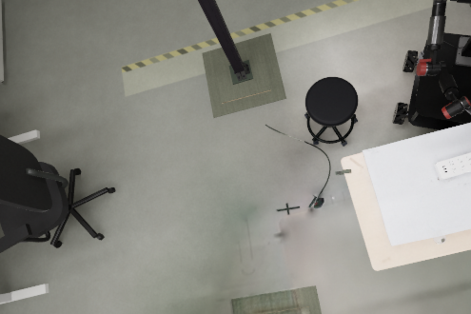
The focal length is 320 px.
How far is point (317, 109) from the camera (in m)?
1.970
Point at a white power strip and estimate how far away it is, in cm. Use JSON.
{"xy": [470, 159], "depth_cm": 156.5}
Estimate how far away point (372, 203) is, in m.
1.643
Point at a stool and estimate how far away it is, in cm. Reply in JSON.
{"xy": [341, 102], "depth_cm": 195.7}
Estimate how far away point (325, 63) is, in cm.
251.3
